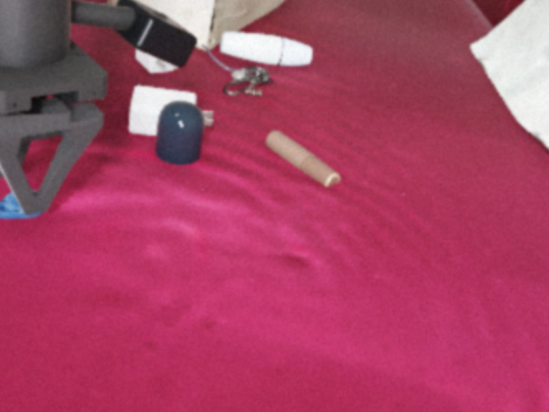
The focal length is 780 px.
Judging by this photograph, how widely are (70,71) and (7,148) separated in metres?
0.054

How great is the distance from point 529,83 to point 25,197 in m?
0.508

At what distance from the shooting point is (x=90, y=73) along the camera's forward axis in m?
0.440

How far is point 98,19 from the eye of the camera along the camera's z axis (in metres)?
0.468

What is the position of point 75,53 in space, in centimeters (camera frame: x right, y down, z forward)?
(-11.5, -8.8, 45.8)

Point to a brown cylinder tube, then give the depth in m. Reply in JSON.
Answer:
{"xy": [278, 141], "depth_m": 0.622}

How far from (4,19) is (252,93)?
1.031 ft

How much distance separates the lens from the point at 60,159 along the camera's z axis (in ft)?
1.560

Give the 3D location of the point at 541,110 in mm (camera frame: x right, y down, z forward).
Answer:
(250, -90, 725)

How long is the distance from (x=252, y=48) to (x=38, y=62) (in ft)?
1.145

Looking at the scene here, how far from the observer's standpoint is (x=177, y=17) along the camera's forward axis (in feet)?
2.540

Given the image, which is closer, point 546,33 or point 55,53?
point 55,53

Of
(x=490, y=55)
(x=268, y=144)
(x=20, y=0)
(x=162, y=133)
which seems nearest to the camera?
(x=20, y=0)

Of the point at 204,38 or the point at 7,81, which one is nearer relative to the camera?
the point at 7,81

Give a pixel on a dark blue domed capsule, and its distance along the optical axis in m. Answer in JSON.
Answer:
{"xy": [177, 121], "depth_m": 0.575}

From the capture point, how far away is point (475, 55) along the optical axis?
2.894 ft

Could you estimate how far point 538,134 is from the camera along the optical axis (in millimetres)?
708

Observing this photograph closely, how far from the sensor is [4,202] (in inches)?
20.14

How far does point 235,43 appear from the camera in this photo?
757mm
